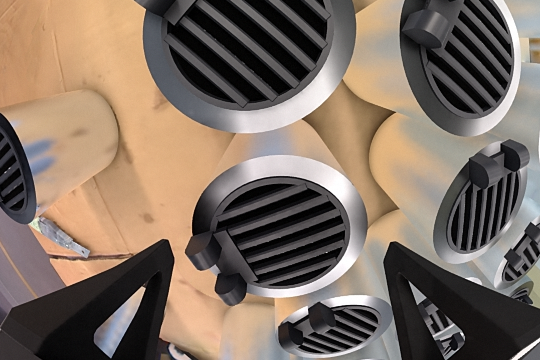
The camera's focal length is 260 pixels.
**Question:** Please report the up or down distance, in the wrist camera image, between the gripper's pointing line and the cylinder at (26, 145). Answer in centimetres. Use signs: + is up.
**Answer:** 4.9

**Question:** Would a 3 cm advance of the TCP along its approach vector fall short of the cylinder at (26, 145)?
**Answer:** No.

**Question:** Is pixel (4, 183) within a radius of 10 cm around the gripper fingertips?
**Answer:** No.

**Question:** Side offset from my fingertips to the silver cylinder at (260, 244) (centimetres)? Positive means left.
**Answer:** 0.9

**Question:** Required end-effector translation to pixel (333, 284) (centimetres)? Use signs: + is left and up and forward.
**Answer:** (-3.3, -4.7, 1.8)

